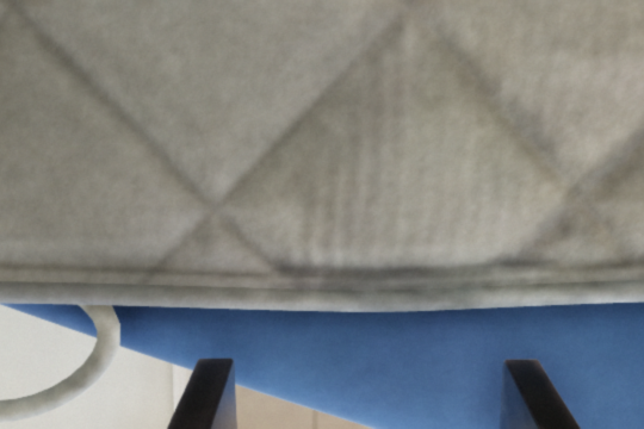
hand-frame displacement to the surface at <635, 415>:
right: 0.063 m, down: 0.013 m and forward: 0.013 m
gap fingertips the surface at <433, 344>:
0.020 m
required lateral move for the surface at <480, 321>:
right
